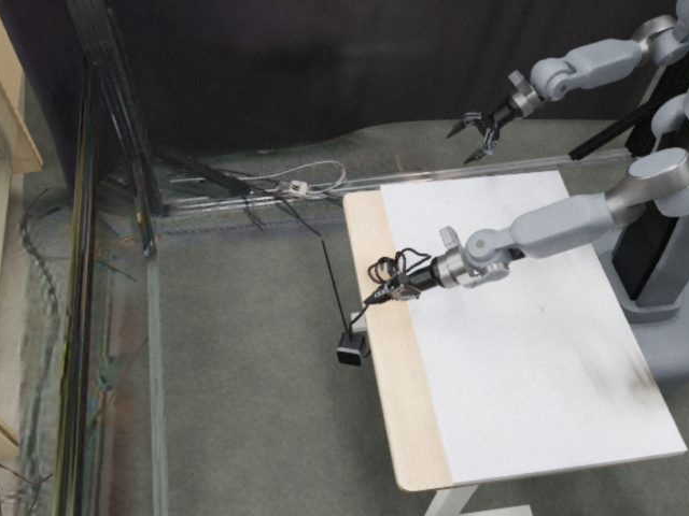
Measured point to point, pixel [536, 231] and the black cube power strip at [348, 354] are 1.9 feet apart.
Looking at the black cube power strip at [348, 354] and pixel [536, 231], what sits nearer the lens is pixel [536, 231].
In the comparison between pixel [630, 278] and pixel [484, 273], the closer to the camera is pixel [484, 273].
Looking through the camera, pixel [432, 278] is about 4.4 feet away.
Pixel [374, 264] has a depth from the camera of 5.1 feet.
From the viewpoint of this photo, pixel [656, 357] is 6.2 feet away.
